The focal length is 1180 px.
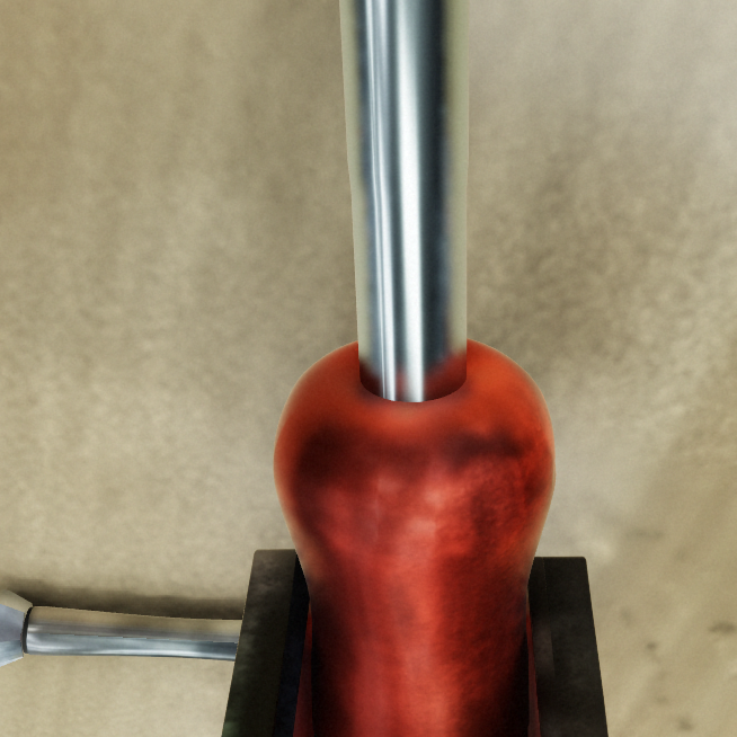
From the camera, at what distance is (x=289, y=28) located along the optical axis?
134mm

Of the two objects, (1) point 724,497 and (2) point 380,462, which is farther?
(1) point 724,497

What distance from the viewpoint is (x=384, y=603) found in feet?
0.37

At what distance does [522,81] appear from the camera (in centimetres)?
13.6

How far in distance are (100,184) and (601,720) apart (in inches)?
3.37

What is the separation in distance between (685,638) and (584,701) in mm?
79

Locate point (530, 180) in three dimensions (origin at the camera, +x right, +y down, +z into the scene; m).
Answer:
(0.020, -0.023, 0.143)

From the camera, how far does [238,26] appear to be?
13.4cm

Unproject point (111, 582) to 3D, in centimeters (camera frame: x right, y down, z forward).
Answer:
(-4.0, 3.4, 18.7)

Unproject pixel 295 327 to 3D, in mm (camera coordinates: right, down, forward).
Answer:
(-10, -5, 157)

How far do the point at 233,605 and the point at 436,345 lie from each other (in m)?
0.09

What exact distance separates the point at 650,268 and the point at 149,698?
0.378 feet

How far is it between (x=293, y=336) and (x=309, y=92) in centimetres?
3.4

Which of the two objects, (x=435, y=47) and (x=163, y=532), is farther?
(x=163, y=532)

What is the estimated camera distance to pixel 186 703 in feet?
0.67

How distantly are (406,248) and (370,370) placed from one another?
1.4 cm

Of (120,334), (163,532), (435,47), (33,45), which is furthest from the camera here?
(163,532)

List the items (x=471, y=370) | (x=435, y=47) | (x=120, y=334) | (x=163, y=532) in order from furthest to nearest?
(x=163, y=532) > (x=120, y=334) > (x=471, y=370) > (x=435, y=47)

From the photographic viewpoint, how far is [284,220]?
5.82 inches

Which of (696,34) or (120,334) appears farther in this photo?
(120,334)

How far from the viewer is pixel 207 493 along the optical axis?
6.90 inches

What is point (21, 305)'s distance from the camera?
15.7cm

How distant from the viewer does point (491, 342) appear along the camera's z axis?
6.19 inches
